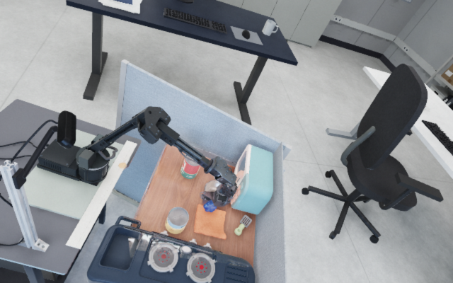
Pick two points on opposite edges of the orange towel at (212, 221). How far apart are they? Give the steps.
Real span ~ 10.0 cm
Endpoints: (195, 217), (223, 224)
Span in pixels = sqrt((223 - 195)**2 + (224 - 217)**2) = 29 px
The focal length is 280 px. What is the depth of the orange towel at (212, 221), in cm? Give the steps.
Depth = focal length * real span / span in pixels = 280 * 10.0 / 29 = 96.6 cm
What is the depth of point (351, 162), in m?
1.83
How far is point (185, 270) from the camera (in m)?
0.78
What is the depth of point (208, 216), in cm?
95.8
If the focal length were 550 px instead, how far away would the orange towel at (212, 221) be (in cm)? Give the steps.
Depth = focal length * real span / span in pixels = 550 * 10.0 / 29 = 189.7 cm
